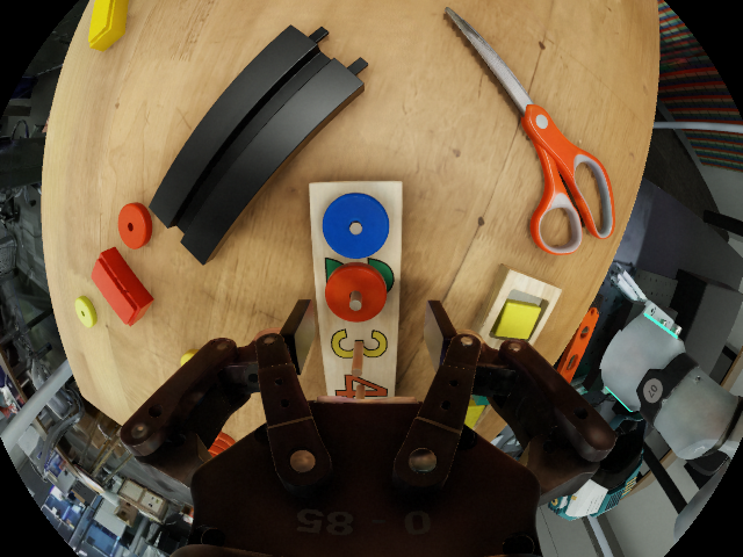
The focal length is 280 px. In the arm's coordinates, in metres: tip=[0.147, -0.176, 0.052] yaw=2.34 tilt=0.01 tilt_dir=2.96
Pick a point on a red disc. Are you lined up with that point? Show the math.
Red disc: at (354, 280)
Spot straight below the gripper: (368, 299)
Error right in the image ≈ -0.008 m
Error up in the image ≈ 0.012 m
Image right, in the arm's axes = (cos(yaw), sin(yaw)) = (cos(2.34), sin(2.34)) = (-0.696, 0.718)
Image up, in the arm's axes = (-sin(yaw), cos(yaw)) = (-0.718, -0.696)
Move = error right × image right + error up × image up = -0.008 × (-0.696, 0.718) + 0.012 × (-0.718, -0.696) = (-0.003, -0.014) m
New position = tip + move = (0.147, -0.176) + (-0.003, -0.014) = (0.144, -0.190) m
Length of the move = √((-0.003)² + (-0.014)²) = 0.014 m
Lined up (within 0.02 m)? 0.014 < 0.02, so yes
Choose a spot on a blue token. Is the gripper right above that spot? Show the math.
Blue token: at (372, 215)
Spot straight below the gripper: (368, 299)
Error right in the image ≈ 0.002 m
Error up in the image ≈ 0.050 m
Image right, in the arm's axes = (cos(yaw), sin(yaw)) = (cos(2.34), sin(2.34)) = (-0.696, 0.718)
Image up, in the arm's axes = (-sin(yaw), cos(yaw)) = (-0.718, -0.696)
Move = error right × image right + error up × image up = 0.002 × (-0.696, 0.718) + 0.050 × (-0.718, -0.696) = (-0.037, -0.033) m
New position = tip + move = (0.147, -0.176) + (-0.037, -0.033) = (0.110, -0.209) m
Length of the move = √((-0.037)² + (-0.033)²) = 0.050 m
Lined up (within 0.02 m)? 0.050 ≥ 0.02, so no
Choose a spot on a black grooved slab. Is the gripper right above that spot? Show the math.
Black grooved slab: at (262, 108)
Spot straight below the gripper: (368, 299)
Error right in the image ≈ -0.063 m
Error up in the image ≈ 0.117 m
Image right, in the arm's axes = (cos(yaw), sin(yaw)) = (cos(2.34), sin(2.34)) = (-0.696, 0.718)
Image up, in the arm's axes = (-sin(yaw), cos(yaw)) = (-0.718, -0.696)
Move = error right × image right + error up × image up = -0.063 × (-0.696, 0.718) + 0.117 × (-0.718, -0.696) = (-0.040, -0.127) m
New position = tip + move = (0.147, -0.176) + (-0.040, -0.127) = (0.107, -0.303) m
Length of the move = √((-0.040)² + (-0.127)²) = 0.133 m
Lined up (within 0.02 m)? 0.133 ≥ 0.02, so no
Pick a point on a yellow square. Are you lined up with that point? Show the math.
Yellow square: at (521, 326)
Spot straight below the gripper: (368, 299)
Error right in the image ≈ 0.113 m
Error up in the image ≈ -0.029 m
Image right, in the arm's axes = (cos(yaw), sin(yaw)) = (cos(2.34), sin(2.34)) = (-0.696, 0.718)
Image up, in the arm's axes = (-sin(yaw), cos(yaw)) = (-0.718, -0.696)
Move = error right × image right + error up × image up = 0.113 × (-0.696, 0.718) + (-0.029) × (-0.718, -0.696) = (-0.058, 0.101) m
New position = tip + move = (0.147, -0.176) + (-0.058, 0.101) = (0.089, -0.075) m
Length of the move = √((-0.058)² + 0.101²) = 0.116 m
Lined up (within 0.02 m)? 0.116 ≥ 0.02, so no
